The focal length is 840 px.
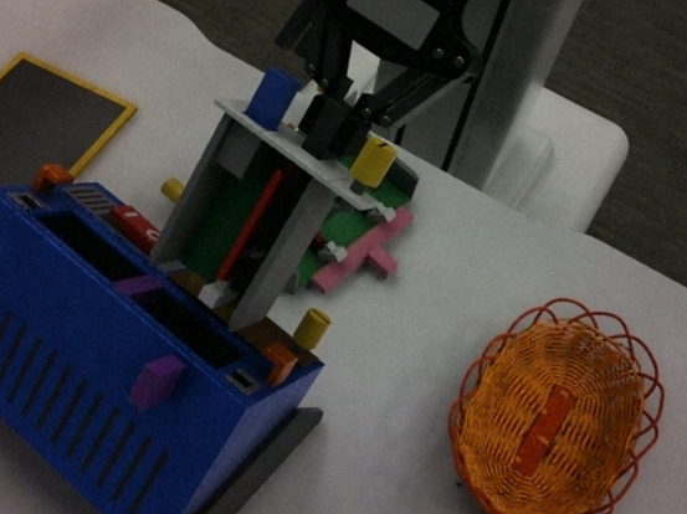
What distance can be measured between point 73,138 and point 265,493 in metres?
0.320

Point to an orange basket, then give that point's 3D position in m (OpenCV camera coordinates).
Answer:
[554, 502], at (0.137, 0.159, 0.549)

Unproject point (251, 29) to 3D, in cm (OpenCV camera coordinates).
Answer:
(-20.1, -49.8, 182.7)

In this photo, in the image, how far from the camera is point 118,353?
435mm

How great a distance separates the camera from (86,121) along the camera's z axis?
0.673 meters

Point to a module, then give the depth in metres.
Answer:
(262, 222), 0.417 metres

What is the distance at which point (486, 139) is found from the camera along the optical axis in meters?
1.084

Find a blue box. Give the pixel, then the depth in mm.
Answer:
(116, 404), 439 mm

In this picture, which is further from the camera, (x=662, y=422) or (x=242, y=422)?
(x=662, y=422)

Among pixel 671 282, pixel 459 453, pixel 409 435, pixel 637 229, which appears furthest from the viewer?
pixel 637 229

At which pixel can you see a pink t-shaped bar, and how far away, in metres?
[383,234], 0.643 metres

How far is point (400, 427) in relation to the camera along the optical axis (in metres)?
0.570

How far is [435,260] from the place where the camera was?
2.131ft

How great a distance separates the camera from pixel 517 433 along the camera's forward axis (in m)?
0.575

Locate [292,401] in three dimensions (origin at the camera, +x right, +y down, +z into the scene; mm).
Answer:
(-29, 83, 482)

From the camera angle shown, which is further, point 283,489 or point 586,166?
point 586,166

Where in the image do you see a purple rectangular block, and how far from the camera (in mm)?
(149, 292), 459 mm

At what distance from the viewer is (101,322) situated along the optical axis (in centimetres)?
43.7

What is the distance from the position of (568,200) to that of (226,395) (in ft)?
3.107

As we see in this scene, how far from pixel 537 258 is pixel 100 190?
33.7 centimetres

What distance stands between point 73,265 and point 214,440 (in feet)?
0.388

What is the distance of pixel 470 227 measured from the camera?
67.1 cm
